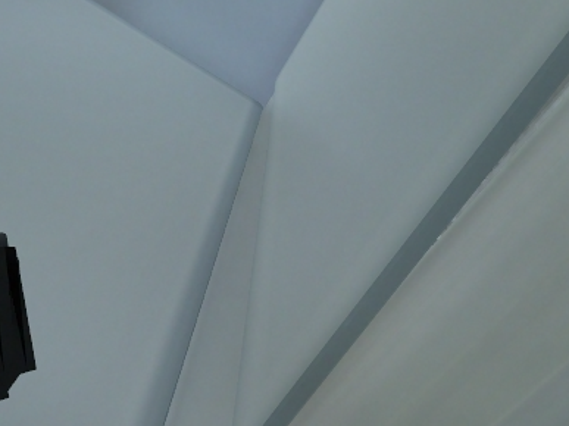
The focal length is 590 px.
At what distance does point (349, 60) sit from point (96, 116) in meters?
0.176

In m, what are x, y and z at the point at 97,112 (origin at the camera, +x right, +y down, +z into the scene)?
(-0.107, -0.058, 0.360)

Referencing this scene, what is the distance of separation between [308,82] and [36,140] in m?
0.138

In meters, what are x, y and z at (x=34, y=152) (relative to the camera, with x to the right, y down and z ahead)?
(-0.119, -0.029, 0.301)

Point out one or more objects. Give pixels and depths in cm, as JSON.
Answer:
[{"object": "flat panel", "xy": [410, 58], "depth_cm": 16.1}]

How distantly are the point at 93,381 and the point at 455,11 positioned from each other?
0.564 feet

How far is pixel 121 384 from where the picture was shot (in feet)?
0.733

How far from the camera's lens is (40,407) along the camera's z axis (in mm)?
201

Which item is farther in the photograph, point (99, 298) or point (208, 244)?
point (208, 244)

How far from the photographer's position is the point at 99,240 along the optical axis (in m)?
0.277

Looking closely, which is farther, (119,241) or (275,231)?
(119,241)

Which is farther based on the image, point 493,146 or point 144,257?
point 144,257

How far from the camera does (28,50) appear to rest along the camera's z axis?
0.372 m

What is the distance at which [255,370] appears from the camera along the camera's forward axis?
145 mm

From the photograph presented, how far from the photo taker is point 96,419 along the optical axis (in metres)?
0.207

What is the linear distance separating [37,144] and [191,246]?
89mm

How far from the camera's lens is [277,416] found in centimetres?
12.0

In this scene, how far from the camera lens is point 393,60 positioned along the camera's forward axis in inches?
6.94
